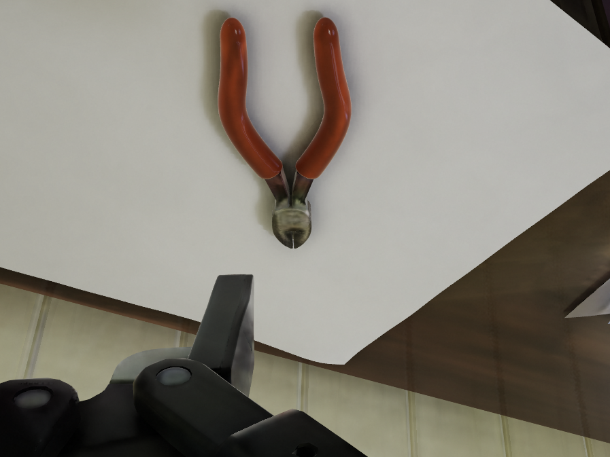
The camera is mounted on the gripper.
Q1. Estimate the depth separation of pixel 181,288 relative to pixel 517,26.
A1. 14.5 centimeters

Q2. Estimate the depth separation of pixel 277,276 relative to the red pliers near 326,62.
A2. 13.0 centimeters

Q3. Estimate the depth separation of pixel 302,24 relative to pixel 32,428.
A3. 16.9 centimeters

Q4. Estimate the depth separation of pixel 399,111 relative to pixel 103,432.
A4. 19.3 centimeters

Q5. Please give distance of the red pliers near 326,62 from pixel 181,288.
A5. 18.1 centimeters

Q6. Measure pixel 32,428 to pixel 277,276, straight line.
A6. 30.1 centimeters

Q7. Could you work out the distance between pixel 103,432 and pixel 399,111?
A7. 21.7 centimeters

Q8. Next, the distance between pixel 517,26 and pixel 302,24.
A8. 7.3 centimeters

